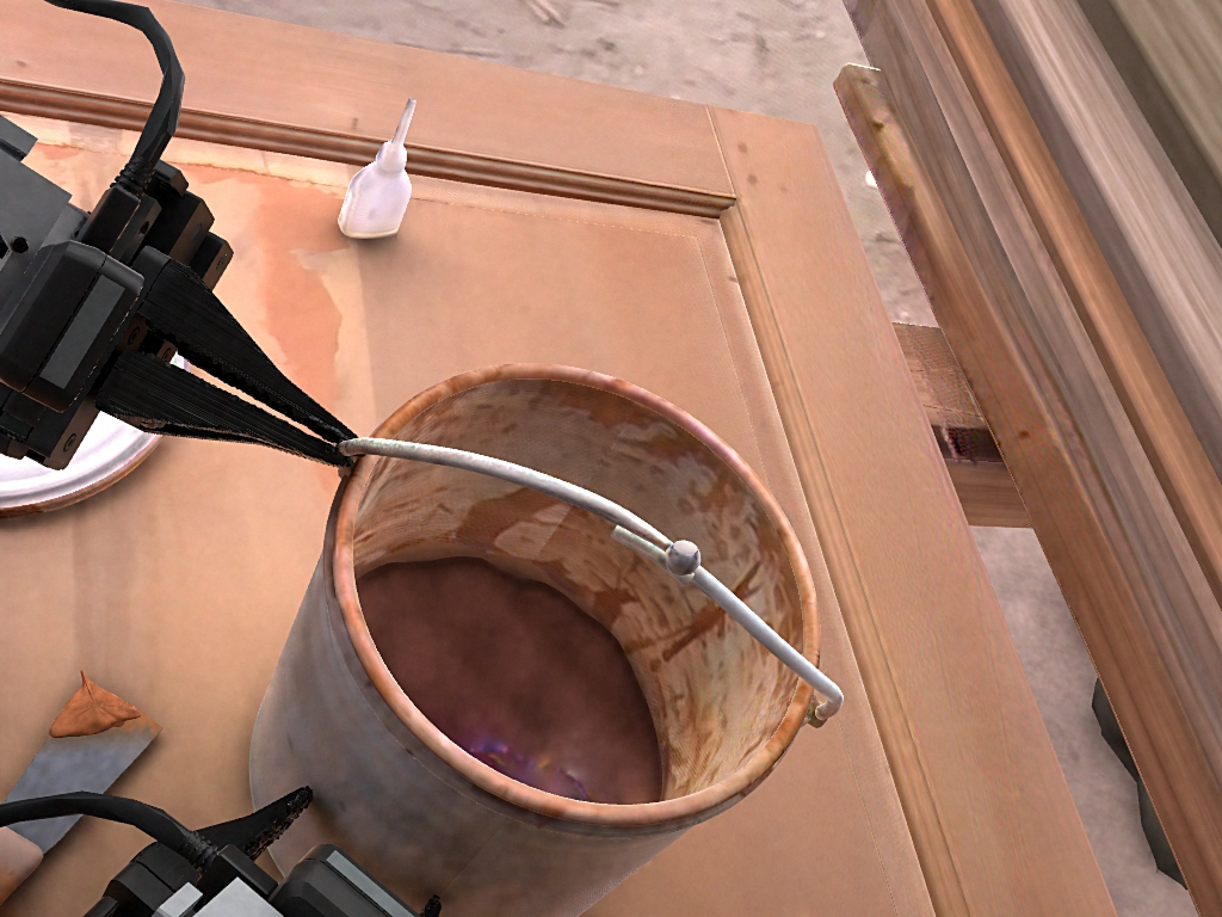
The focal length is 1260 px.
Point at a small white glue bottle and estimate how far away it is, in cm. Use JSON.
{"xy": [368, 197], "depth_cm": 71.2}
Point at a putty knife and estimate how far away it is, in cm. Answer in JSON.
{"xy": [106, 726], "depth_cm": 52.5}
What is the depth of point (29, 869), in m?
0.482
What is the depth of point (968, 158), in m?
1.030
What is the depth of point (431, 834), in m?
0.418
